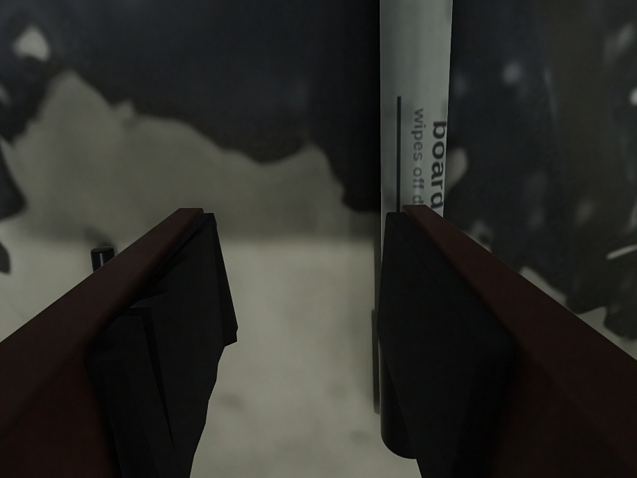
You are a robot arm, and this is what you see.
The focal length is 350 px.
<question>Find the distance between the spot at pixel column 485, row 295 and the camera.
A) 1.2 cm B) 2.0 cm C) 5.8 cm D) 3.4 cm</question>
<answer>D)</answer>
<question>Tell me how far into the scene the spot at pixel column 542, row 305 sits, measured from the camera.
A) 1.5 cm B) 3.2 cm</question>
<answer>B)</answer>
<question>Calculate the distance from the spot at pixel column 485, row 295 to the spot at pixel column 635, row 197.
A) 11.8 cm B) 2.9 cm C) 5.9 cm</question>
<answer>A)</answer>
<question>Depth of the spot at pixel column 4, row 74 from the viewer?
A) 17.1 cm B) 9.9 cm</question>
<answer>B)</answer>
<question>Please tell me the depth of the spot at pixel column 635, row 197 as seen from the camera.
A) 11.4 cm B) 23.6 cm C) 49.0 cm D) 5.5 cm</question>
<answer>A)</answer>
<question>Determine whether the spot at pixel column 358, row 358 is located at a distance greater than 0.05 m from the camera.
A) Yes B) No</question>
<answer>A)</answer>
